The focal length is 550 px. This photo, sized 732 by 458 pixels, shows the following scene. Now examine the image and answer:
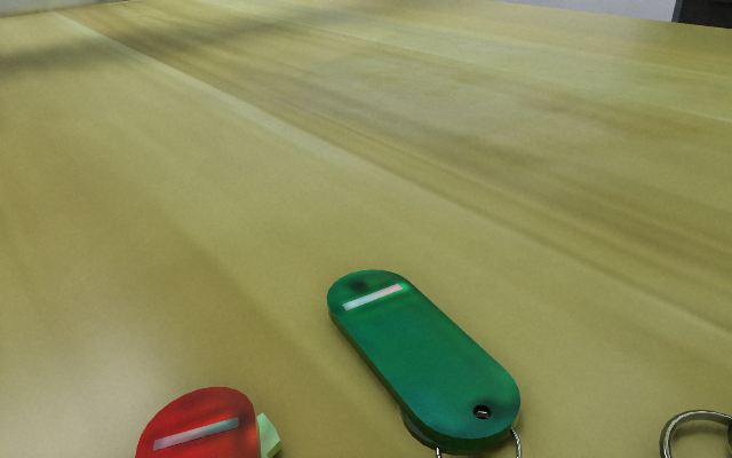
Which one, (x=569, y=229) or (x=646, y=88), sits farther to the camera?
(x=646, y=88)

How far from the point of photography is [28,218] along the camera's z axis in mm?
193

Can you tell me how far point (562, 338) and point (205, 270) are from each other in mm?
99

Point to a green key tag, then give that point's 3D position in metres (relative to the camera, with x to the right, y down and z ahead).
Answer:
[447, 369], at (0.017, 0.029, 0.115)

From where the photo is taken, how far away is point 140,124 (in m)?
0.273

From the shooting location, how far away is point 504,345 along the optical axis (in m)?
0.128

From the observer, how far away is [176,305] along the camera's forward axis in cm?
14.7

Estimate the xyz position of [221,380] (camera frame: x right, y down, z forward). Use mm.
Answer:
(-32, 34, 122)

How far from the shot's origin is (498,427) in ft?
0.335

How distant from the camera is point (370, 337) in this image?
0.124m

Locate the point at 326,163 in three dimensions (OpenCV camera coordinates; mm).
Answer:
(-16, -27, 222)

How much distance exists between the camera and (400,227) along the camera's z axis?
17.6 cm

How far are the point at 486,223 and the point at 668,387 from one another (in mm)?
74

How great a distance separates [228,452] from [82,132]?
8.69 inches

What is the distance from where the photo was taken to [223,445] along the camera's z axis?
0.101 meters

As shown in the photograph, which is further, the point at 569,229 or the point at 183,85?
the point at 183,85

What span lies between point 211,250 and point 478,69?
223 millimetres

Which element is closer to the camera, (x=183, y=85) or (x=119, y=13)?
(x=183, y=85)
